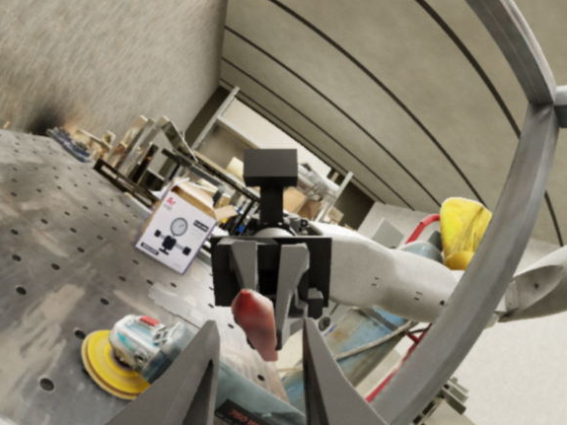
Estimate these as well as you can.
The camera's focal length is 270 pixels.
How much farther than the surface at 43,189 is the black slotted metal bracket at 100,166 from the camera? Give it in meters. 0.431 metres
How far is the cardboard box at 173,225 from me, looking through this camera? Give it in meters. 0.612 metres
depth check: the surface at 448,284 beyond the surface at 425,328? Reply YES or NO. NO
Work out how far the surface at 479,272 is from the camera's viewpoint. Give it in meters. 0.148 metres
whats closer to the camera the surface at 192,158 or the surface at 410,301 the surface at 410,301
